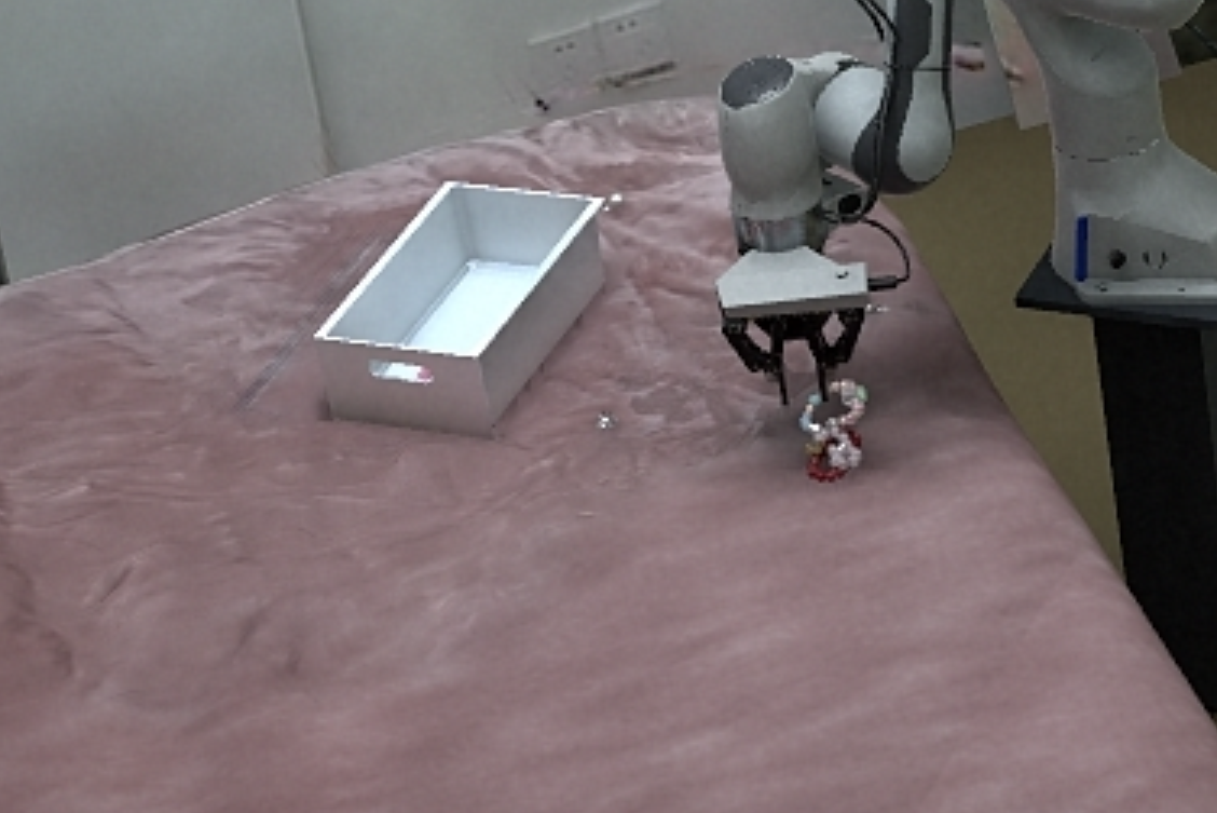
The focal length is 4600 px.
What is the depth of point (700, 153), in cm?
485.4
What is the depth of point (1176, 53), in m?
5.911
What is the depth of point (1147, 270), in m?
4.504
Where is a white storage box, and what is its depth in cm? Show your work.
Location: (477, 299)
Edge pixels: (388, 250), (543, 359)
Size in the image = √((543 - 388)² + (359 - 250)²) = 189 px
Real size ≈ 19.6 cm
Distance = focal length · real size / size in the image = 4600 · 19.6 / 189 = 477.0 cm
